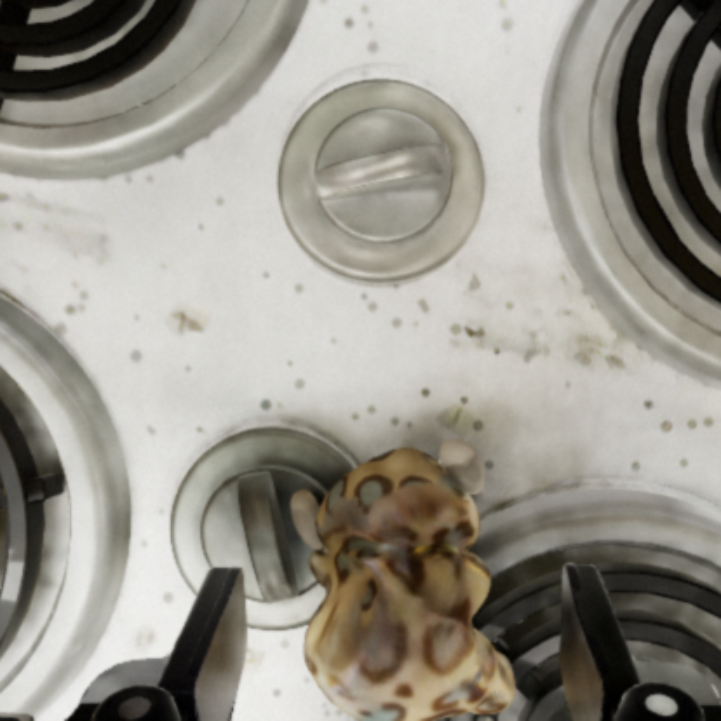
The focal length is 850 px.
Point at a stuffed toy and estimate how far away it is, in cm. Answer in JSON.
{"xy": [411, 514], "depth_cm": 18.4}
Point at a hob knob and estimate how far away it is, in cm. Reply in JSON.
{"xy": [356, 175], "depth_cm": 20.3}
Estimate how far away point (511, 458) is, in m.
0.223
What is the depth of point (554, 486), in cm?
22.3
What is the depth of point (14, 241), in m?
0.224
